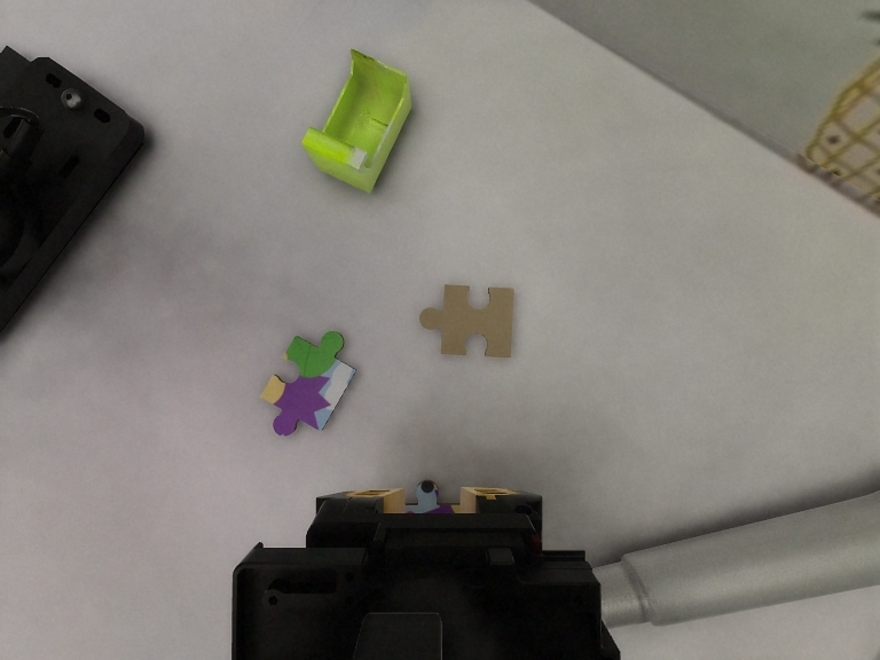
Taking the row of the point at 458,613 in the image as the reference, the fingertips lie above it.
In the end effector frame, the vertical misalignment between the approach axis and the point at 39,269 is 131 millimeters up.
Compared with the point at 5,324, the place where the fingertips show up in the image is lower.
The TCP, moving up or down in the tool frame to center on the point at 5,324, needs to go 98 millimeters up.
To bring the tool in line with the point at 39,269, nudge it left.
